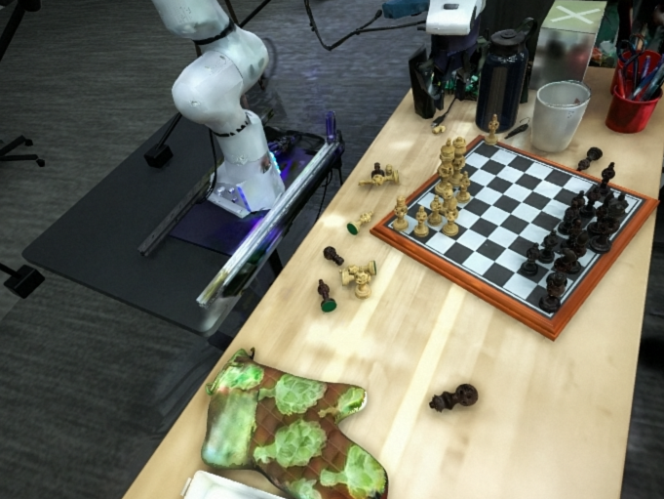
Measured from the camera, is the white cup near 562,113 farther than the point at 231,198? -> no
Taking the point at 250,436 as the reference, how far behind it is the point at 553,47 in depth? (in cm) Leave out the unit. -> 42.7
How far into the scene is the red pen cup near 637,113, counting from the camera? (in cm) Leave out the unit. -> 96.8
